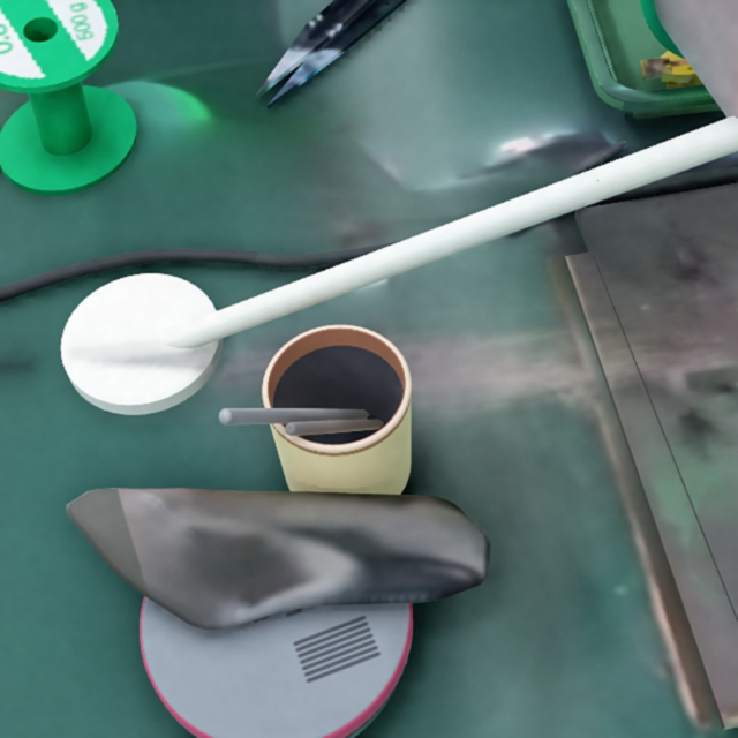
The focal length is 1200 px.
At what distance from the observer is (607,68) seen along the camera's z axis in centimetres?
49.3

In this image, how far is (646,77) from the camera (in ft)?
1.65

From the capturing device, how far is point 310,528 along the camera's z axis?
376 mm

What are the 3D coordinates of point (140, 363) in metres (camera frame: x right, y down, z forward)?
(-0.084, -0.002, 0.443)

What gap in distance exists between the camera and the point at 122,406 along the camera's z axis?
0.44 meters

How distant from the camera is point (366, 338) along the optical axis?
39.2 centimetres

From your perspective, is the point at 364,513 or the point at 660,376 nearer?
the point at 364,513

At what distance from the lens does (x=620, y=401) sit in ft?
1.41

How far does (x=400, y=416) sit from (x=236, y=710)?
10.0 cm

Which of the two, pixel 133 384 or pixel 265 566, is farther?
pixel 133 384

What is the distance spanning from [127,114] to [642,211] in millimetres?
223

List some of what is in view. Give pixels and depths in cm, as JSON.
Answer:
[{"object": "black tweezers", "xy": [337, 29], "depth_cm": 53.9}, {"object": "grey stick", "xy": [351, 427], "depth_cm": 39.9}, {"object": "white stand", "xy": [142, 344], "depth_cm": 44.8}]

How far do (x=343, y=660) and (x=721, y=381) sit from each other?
0.563ft

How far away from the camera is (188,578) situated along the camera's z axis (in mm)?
371

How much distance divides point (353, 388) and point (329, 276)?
40 millimetres

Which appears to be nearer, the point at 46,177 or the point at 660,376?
the point at 660,376

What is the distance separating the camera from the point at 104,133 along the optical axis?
1.695 feet

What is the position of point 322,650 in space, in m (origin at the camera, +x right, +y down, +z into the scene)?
(-0.014, 0.085, 0.364)
